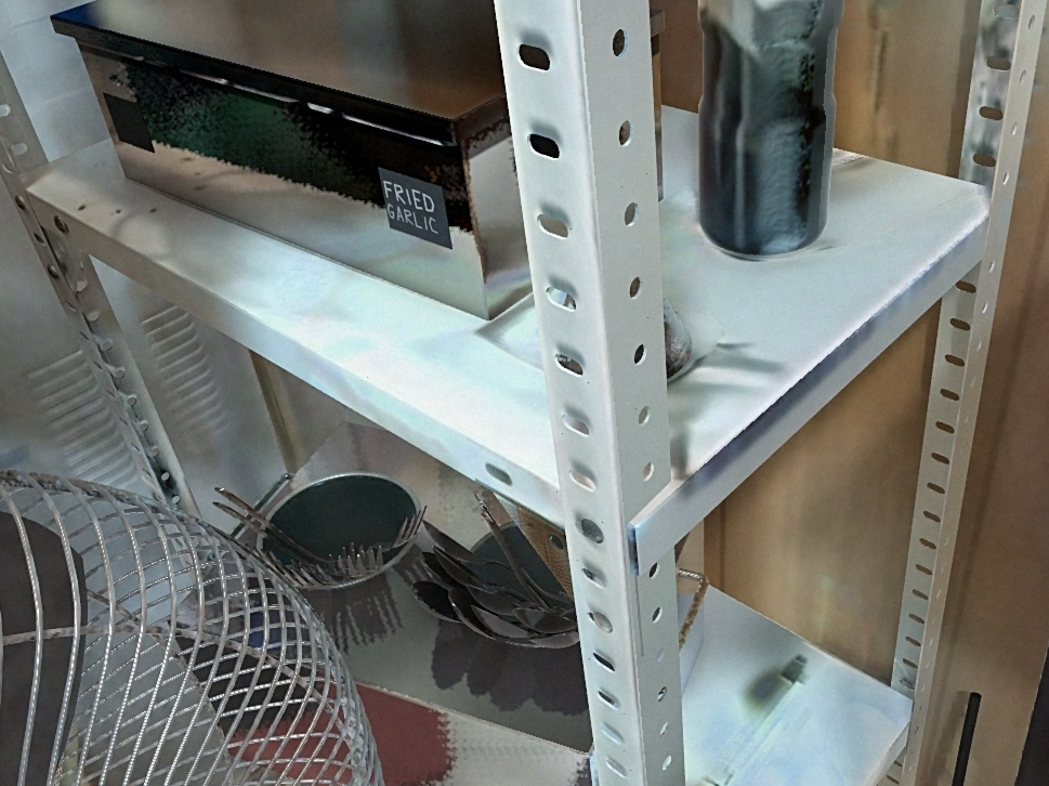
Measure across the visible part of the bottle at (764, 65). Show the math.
True size ≈ 5.6 cm
Edges: (702, 65), (834, 65)
Apparent size = 834 - 702 = 132 px
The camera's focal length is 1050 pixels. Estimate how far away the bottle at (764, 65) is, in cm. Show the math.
Distance from the camera = focal length · true size / apparent size = 1050 · 5.6 / 132 = 44.5 cm
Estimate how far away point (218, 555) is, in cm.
33.3
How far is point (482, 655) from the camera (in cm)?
66.4
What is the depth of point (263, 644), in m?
0.336
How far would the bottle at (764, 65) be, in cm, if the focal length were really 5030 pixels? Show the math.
Distance from the camera = focal length · true size / apparent size = 5030 · 5.6 / 132 = 213.4 cm
